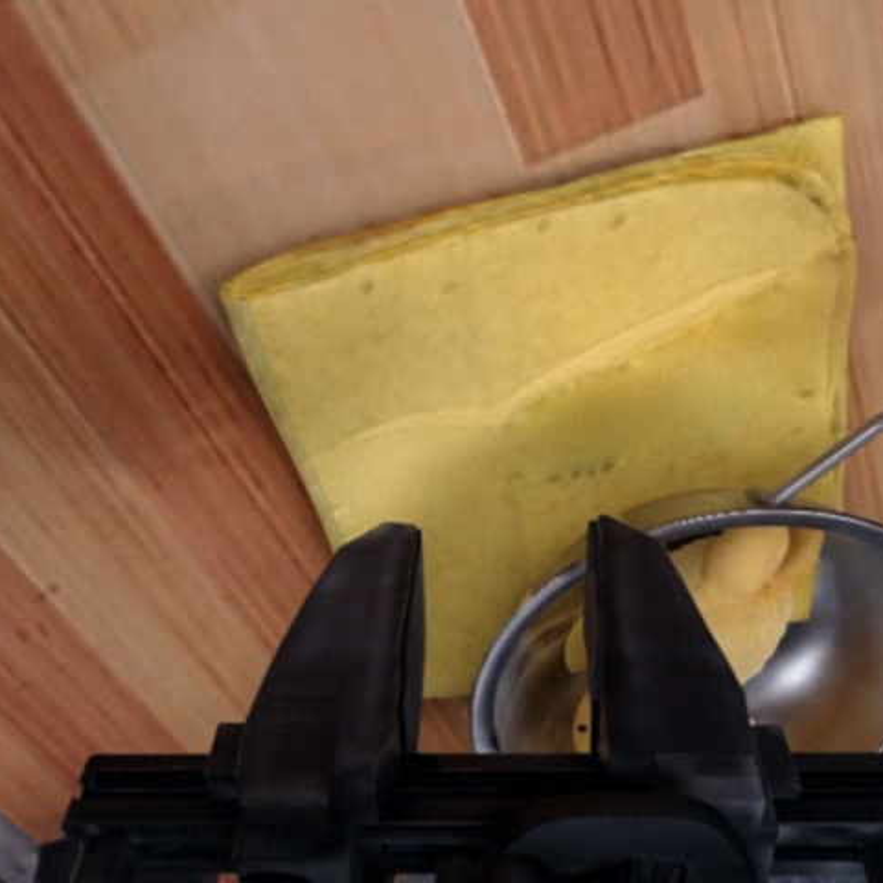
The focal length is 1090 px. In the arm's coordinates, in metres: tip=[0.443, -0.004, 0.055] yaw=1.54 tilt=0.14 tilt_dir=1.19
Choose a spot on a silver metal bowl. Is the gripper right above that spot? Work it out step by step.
Silver metal bowl: pixel (845, 665)
Going straight down, the gripper lands at: (474, 407)
Gap right in the image ≈ 0.079 m
Gap up in the image ≈ -0.070 m
Image right, in the arm's axes = (cos(yaw), sin(yaw)) = (cos(1.54), sin(1.54)) = (0.031, 1.000)
Image up, in the arm's axes = (-sin(yaw), cos(yaw)) = (-1.000, 0.031)
Move = gap right × image right + gap up × image up = 0.079 × (0.031, 1.000) + (-0.070) × (-1.000, 0.031) = (0.072, 0.077) m
Target = tip + move = (0.443, -0.004) + (0.072, 0.077) = (0.515, 0.073) m
Distance to move = √(0.072² + 0.077²) = 0.105 m
Lined up (within 0.02 m)? 0.105 ≥ 0.02, so no
